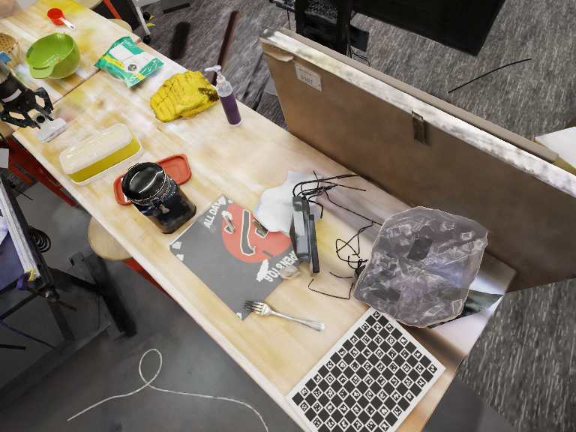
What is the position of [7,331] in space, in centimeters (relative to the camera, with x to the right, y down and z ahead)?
(-142.4, 58.5, 163.5)

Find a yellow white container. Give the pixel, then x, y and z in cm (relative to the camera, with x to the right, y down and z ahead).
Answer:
(102, 149), at (-56.9, -20.3, 98.5)

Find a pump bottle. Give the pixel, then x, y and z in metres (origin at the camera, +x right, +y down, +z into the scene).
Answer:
(231, 103), at (-0.172, -0.344, 0.980)

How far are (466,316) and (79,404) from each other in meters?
1.879

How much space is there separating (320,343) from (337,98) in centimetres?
55.5

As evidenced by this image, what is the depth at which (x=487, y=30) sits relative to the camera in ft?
4.020

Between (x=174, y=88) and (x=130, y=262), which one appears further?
(x=130, y=262)

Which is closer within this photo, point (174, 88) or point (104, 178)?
point (104, 178)

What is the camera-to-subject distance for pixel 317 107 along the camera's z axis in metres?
0.786

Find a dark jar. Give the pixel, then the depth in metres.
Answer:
[156, 207], 0.802 metres

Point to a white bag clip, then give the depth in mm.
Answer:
[51, 131], 940 mm

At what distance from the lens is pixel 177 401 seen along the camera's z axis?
1607 millimetres

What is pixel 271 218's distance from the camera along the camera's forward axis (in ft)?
2.920

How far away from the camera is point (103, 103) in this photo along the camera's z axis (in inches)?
46.42

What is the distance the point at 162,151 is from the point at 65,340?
4.009ft

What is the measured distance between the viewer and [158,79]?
3.957ft

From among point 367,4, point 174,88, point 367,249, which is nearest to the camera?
point 367,249

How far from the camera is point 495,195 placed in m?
0.605

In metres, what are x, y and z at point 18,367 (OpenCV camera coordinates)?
(-1.302, 0.730, 1.553)

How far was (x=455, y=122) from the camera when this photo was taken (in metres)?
0.550

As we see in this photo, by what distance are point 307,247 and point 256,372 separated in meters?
0.311
